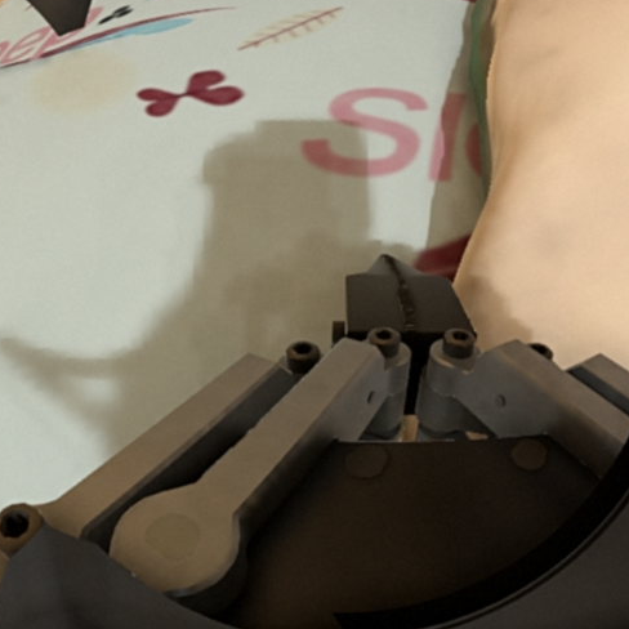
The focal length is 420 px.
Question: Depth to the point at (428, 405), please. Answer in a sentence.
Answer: I'd estimate 71 millimetres.

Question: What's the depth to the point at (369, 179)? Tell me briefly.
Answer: 180 millimetres, roughly.

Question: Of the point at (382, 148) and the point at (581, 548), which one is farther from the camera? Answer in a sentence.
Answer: The more distant is the point at (382, 148).

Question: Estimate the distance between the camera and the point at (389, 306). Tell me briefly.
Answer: Around 83 millimetres.

